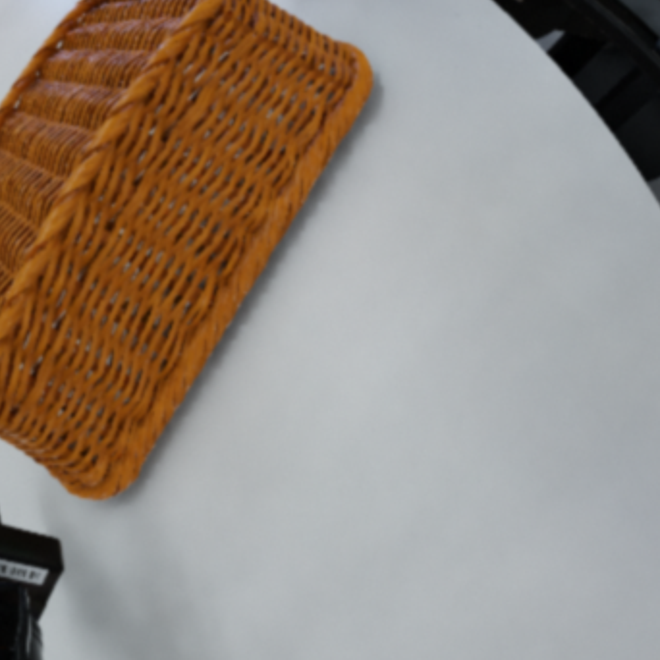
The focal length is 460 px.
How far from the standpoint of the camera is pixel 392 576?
0.559ft

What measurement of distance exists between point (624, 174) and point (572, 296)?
0.230 ft

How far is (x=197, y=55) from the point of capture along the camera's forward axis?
0.161 m

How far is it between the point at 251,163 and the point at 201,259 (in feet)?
0.161

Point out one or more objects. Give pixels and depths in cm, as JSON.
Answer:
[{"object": "orange brown basket", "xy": [39, 149], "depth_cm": 17.8}]

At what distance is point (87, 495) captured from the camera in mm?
202

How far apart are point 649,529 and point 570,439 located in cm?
5.4

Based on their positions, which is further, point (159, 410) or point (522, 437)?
point (159, 410)

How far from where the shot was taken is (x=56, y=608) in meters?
0.210

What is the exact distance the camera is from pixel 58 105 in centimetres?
18.2

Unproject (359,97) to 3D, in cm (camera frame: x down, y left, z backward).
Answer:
(-11.7, -1.8, -21.3)

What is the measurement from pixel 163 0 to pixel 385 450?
23.3cm

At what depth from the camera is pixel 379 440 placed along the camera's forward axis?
0.612 feet

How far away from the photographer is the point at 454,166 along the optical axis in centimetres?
20.6

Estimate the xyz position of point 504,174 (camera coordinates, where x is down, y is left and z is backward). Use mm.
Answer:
(-72, -83, -198)

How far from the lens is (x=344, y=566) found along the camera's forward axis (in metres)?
0.177

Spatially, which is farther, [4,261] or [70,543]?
[70,543]
